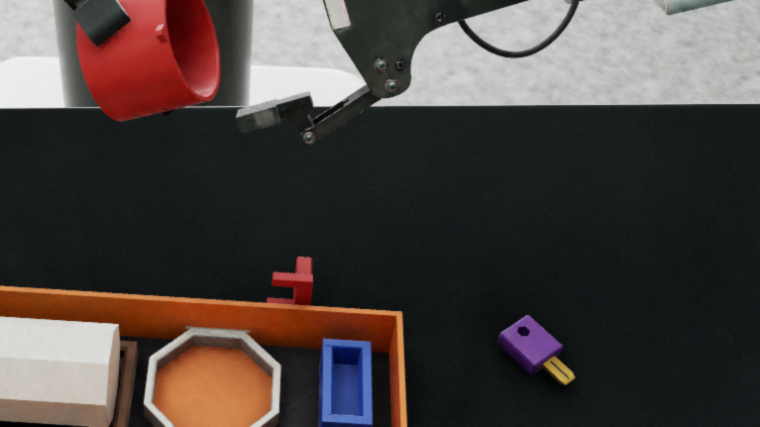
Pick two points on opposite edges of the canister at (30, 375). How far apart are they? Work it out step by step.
Actual size ~ 4.8 cm
Opposite edges: (27, 422), (34, 319)
Size in the image = sqrt((34 - 27)**2 + (422 - 319)**2) = 103 px
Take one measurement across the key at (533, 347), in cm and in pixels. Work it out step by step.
Actual size ~ 4.1 cm
Opposite edges: (510, 326), (570, 382)
Size in the image = sqrt((570 - 510)**2 + (382 - 326)**2) = 82 px
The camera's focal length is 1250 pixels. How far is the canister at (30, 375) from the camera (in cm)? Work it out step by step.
Depth = focal length * actual size / size in the image = 1250 * 4.8 / 103 = 58.3 cm
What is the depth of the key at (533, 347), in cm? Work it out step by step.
Depth = focal length * actual size / size in the image = 1250 * 4.1 / 82 = 62.5 cm
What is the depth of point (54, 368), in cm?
57.6
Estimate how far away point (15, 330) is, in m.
0.59
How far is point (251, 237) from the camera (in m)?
0.71
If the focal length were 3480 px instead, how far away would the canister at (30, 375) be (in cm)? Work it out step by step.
Depth = focal length * actual size / size in the image = 3480 * 4.8 / 103 = 162.2 cm
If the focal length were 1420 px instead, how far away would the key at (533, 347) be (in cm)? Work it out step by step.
Depth = focal length * actual size / size in the image = 1420 * 4.1 / 82 = 71.0 cm
